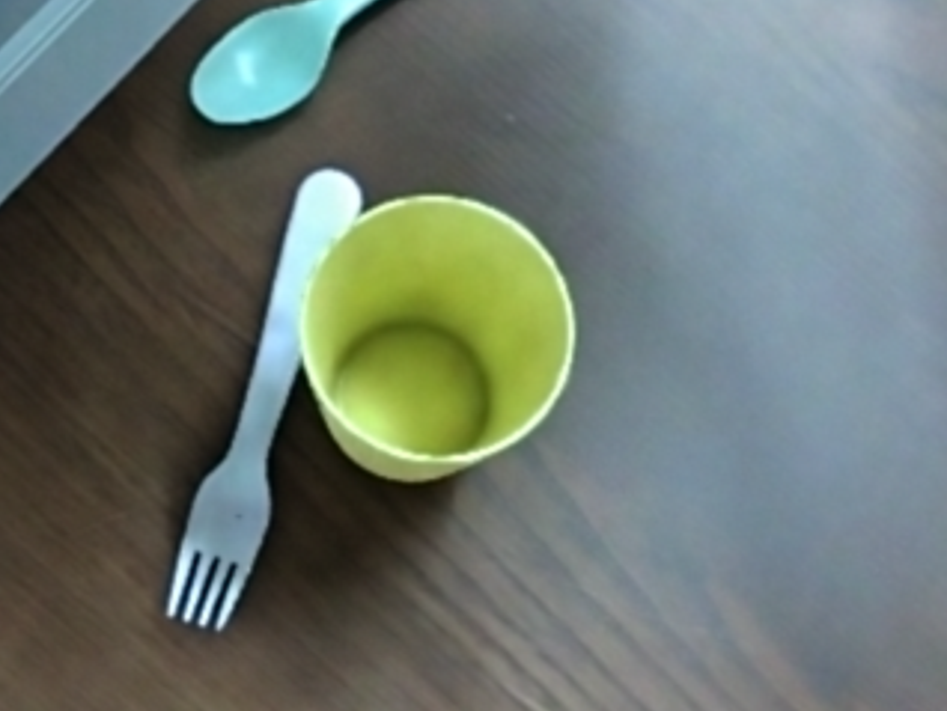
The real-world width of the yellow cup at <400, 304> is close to 8 cm.
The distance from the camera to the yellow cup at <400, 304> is 50 cm.
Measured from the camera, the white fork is 49 cm away.
